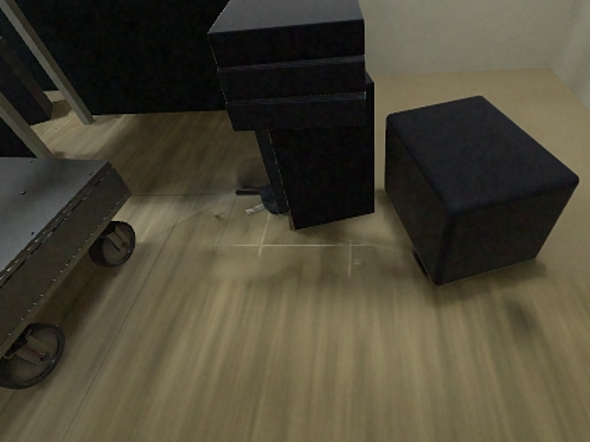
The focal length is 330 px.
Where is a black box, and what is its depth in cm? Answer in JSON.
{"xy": [497, 196], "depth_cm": 78.3}
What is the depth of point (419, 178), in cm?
91.0
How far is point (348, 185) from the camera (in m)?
1.111
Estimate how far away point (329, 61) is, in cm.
66.3
